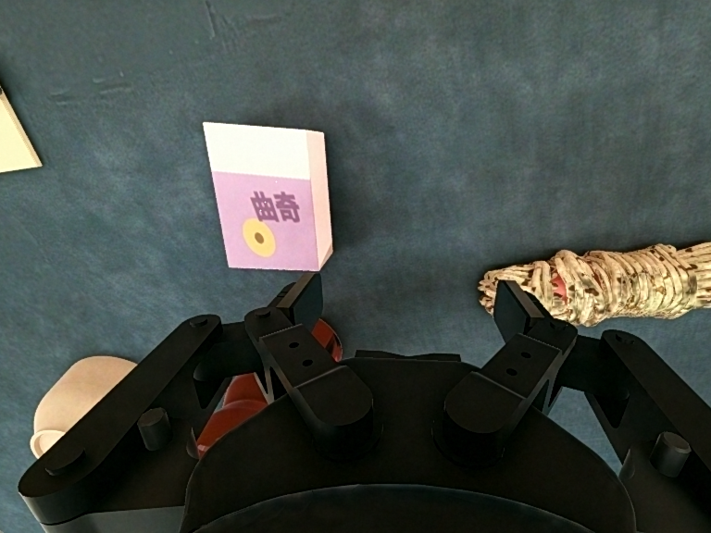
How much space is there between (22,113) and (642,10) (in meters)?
0.401

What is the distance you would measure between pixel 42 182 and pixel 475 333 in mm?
353

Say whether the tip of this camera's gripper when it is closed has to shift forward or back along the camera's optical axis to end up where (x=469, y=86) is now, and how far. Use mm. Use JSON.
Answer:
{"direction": "forward", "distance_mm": 30}

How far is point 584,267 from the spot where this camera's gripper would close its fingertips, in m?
0.123

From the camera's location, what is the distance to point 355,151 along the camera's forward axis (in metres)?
0.211

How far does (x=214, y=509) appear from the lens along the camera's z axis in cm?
5.4

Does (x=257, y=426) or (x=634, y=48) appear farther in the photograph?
(x=634, y=48)

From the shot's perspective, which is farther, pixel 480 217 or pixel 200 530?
pixel 480 217

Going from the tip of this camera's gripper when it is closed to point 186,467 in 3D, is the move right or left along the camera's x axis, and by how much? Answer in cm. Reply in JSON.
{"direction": "left", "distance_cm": 6.2}

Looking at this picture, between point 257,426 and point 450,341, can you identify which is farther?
point 450,341

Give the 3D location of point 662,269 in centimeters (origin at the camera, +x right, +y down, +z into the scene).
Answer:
(19.4, 0.2, 16.5)

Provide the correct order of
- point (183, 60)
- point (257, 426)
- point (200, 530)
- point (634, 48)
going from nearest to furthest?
point (200, 530), point (257, 426), point (634, 48), point (183, 60)

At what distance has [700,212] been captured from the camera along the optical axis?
0.590ft

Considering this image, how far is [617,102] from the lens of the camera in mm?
169

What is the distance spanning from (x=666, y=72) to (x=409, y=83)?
0.155 metres

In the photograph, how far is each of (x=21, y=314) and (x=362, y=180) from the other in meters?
0.332

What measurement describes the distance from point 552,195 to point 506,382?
0.600ft

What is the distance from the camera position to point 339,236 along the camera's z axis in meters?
0.236

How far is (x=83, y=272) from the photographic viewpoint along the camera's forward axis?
290 millimetres

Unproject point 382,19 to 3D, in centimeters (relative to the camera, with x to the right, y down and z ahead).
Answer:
(1.9, -14.7, 18.1)

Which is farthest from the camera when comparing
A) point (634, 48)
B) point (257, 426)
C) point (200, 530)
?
point (634, 48)

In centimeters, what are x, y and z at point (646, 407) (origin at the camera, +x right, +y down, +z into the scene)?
(7.2, 3.5, 6.5)

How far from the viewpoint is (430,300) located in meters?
0.242

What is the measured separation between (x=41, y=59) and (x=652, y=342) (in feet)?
1.601

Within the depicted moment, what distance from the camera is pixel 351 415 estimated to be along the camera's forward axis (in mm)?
59

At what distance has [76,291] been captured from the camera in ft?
0.981

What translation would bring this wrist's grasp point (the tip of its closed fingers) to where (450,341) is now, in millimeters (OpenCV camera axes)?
(56, 54, 100)
